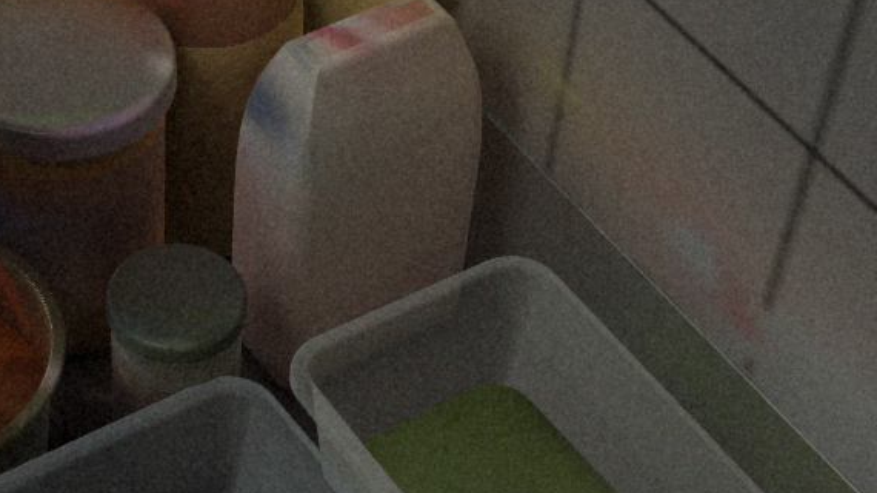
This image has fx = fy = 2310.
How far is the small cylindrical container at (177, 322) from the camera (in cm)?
110.0
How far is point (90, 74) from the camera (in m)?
1.064
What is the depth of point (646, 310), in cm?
108.5
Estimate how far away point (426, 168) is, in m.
1.091
